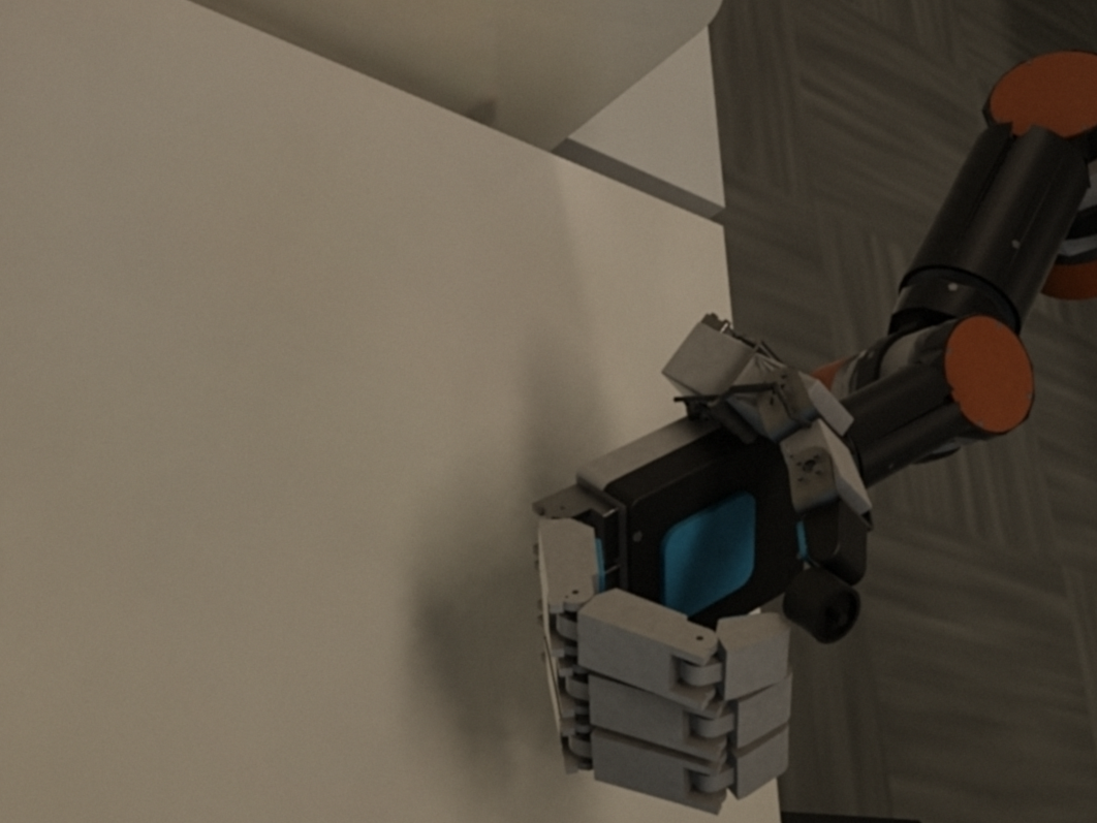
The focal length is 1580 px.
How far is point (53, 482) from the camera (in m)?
0.685
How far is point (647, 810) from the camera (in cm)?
83.6
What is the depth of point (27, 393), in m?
0.692
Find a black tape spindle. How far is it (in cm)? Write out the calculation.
Position in the image: (836, 611)
Edge pixels: (789, 584), (853, 626)
Apparent span = sqrt((853 - 789)**2 + (626 - 584)**2) = 77 px
Real span ~ 3.1 cm
Depth = focal length * real span / apparent span = 1580 * 3.1 / 77 = 63.6 cm
